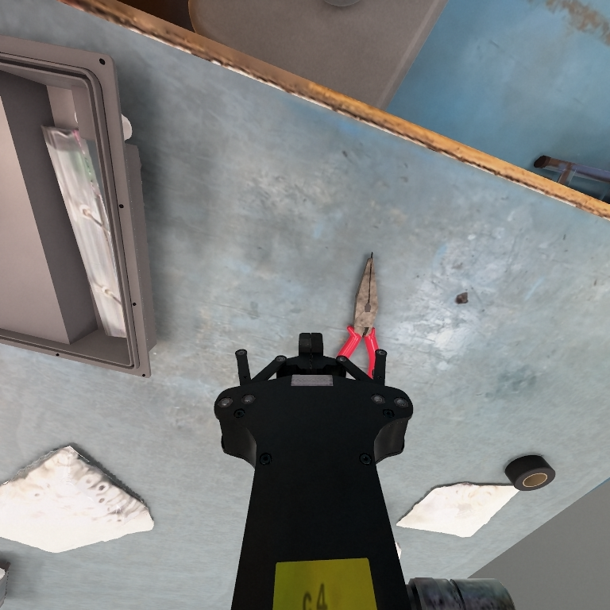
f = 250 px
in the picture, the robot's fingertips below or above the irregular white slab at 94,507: Above
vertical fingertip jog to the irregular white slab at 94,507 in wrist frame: Down 29 cm
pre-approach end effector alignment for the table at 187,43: Left 8 cm / up 18 cm
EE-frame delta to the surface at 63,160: Left 17 cm / up 12 cm / forward 5 cm
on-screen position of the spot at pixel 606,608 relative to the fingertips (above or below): Below
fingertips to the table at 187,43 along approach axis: 7 cm
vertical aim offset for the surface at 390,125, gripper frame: Up 14 cm
